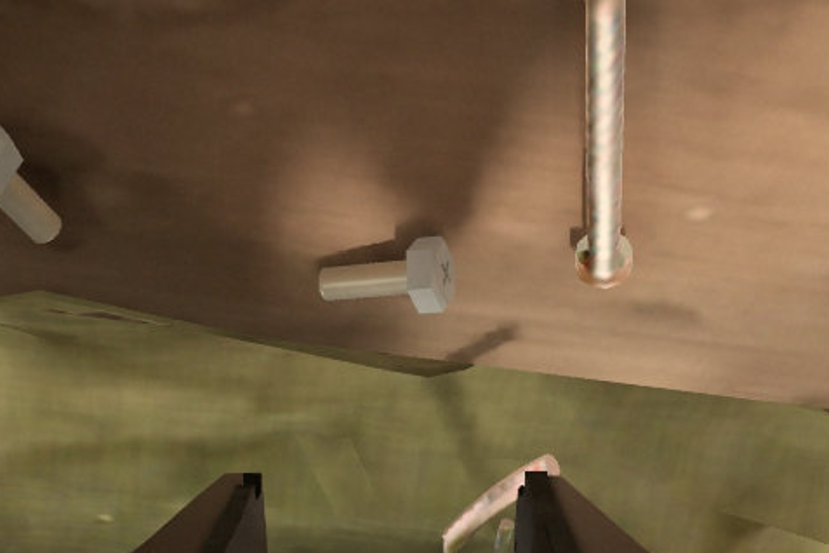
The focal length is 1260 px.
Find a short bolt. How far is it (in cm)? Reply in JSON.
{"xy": [411, 275], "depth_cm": 17.7}
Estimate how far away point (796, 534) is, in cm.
25.7
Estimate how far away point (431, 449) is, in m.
0.246
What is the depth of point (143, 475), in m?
0.238
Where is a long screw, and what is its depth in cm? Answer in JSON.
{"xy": [596, 263], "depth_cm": 17.7}
